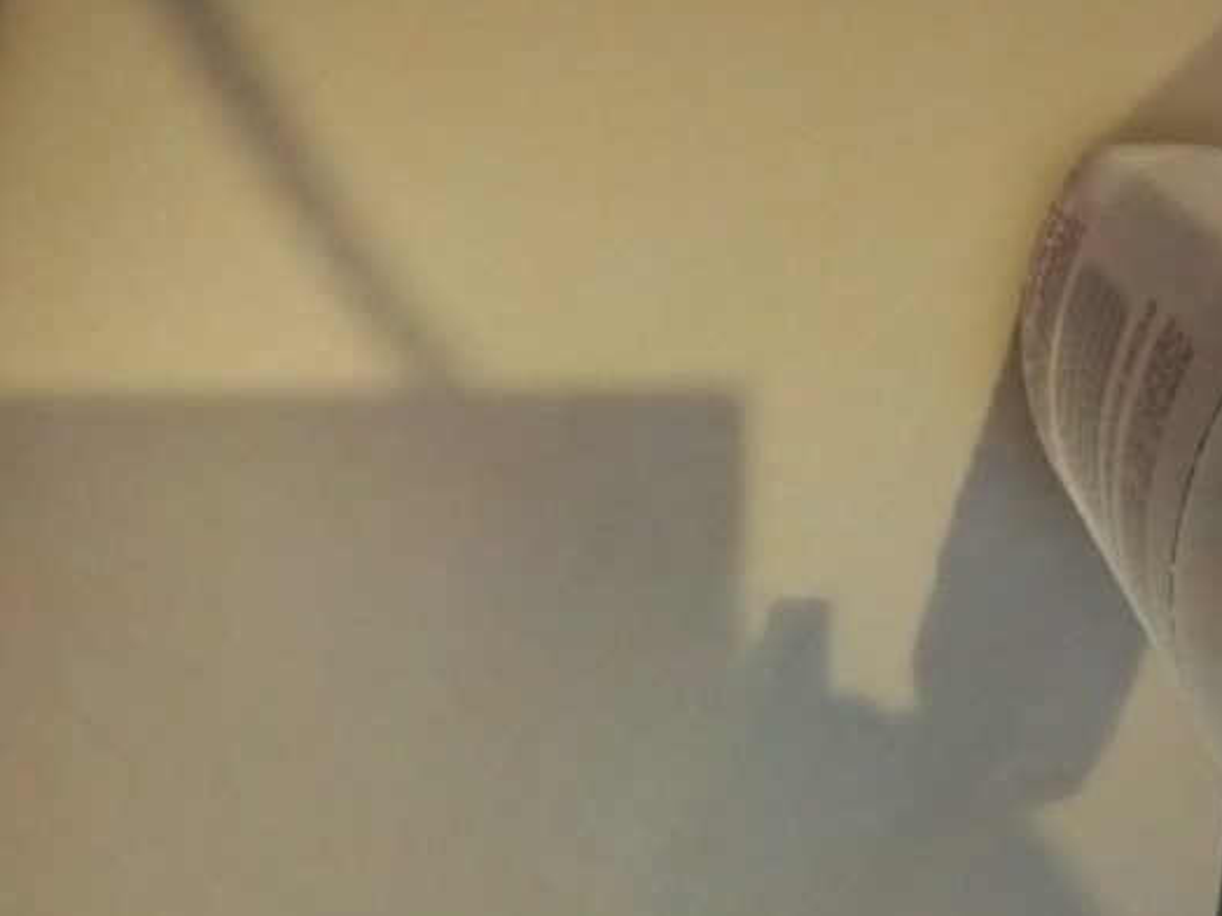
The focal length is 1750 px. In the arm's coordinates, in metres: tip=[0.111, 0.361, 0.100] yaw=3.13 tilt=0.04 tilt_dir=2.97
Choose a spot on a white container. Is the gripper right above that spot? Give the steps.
White container: pixel (1148, 349)
Where the gripper would land: (641, 252)
Error right in the image ≈ 0.051 m
Error up in the image ≈ 0.003 m
Image right, in the arm's axes = (cos(yaw), sin(yaw)) = (cos(3.13), sin(3.13)) = (-1.000, 0.012)
Image up, in the arm's axes = (-sin(yaw), cos(yaw)) = (-0.012, -1.000)
Move = error right · image right + error up · image up = 0.051 · (-1.000, 0.012) + 0.003 · (-0.012, -1.000) = (-0.051, -0.002) m
Goal = tip + move = (0.111, 0.361) + (-0.051, -0.002) = (0.060, 0.359) m
Distance to move = √((-0.051)² + (-0.002)²) = 0.051 m
Lined up (within 0.02 m)? 0.051 ≥ 0.02, so no
